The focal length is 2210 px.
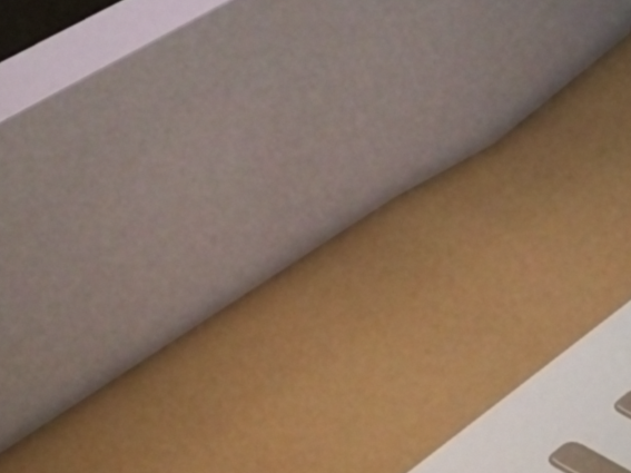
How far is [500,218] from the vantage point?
1.911 feet

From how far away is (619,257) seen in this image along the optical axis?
568mm

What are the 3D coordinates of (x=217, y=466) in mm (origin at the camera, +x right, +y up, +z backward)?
(-22, -52, -505)

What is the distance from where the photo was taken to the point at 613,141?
2.005 ft

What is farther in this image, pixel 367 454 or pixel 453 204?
pixel 453 204

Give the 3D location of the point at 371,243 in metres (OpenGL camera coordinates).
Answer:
(0.014, -0.002, -0.573)

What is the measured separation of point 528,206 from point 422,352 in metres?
0.070

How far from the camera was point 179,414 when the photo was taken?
52.0cm

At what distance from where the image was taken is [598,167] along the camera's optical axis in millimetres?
603

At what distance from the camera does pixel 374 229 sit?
57.8 cm

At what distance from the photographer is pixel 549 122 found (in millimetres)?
620

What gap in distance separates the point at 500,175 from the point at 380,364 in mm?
90

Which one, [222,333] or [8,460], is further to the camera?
[222,333]

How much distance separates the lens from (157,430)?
51.6cm

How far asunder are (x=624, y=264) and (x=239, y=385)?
4.27 inches

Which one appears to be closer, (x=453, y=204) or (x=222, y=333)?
(x=222, y=333)

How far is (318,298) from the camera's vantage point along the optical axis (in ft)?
1.820

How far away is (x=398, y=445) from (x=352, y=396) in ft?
0.068

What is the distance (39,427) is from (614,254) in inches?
6.15

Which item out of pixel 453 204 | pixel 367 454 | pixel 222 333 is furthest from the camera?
pixel 453 204

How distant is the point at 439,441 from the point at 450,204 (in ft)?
0.315

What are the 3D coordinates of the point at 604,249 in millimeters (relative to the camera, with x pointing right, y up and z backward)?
(75, -3, -571)

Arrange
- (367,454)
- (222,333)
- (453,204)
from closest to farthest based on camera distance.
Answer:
(367,454), (222,333), (453,204)
